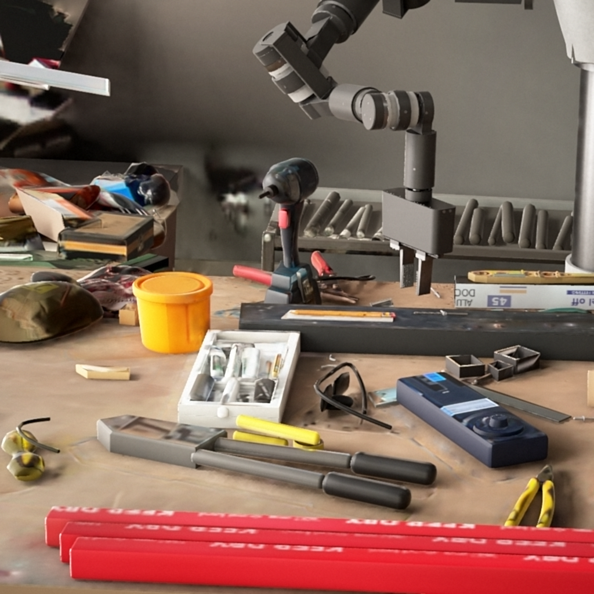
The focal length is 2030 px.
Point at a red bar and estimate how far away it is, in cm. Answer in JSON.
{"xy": [511, 572], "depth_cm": 236.6}
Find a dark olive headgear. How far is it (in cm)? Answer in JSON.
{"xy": [24, 309], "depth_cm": 320.5}
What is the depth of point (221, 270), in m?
4.875
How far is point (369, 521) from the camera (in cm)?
248.6
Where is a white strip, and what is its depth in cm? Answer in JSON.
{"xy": [334, 318], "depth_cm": 321.2}
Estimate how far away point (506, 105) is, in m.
4.674
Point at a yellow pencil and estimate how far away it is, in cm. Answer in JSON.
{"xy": [332, 313], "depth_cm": 321.7}
